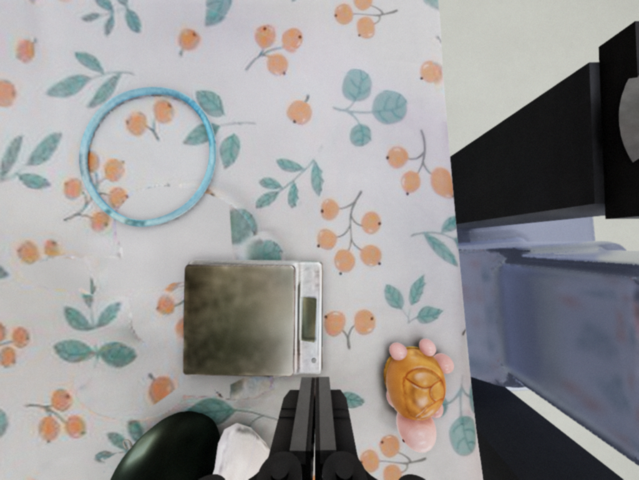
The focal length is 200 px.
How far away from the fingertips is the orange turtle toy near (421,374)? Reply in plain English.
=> About 11.9 cm straight-line.
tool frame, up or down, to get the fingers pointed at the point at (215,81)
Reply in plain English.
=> For pointing at the point at (215,81), the required vertical shift in gripper coordinates is up.
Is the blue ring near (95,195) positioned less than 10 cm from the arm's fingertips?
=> no
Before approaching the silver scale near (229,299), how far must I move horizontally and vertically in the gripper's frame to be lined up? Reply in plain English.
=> You'd move 7.8 cm to the left and 2.5 cm up.
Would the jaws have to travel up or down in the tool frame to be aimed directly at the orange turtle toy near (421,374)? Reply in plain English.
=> Go down.
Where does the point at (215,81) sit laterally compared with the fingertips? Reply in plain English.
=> It comes to 10.2 cm to the left.
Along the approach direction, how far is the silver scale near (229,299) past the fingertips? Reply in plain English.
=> Around 8.5 cm forward.
